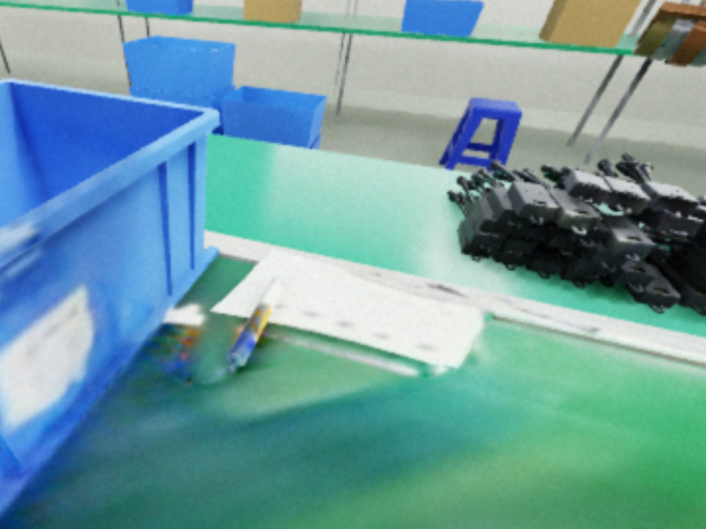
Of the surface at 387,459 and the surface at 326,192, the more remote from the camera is the surface at 326,192.
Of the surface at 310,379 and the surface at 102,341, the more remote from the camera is the surface at 310,379.
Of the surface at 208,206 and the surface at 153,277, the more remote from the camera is the surface at 208,206.
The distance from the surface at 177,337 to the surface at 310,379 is fourteen centimetres.
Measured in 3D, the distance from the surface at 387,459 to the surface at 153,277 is twenty-six centimetres.
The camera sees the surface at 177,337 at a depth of thirty-four centimetres.
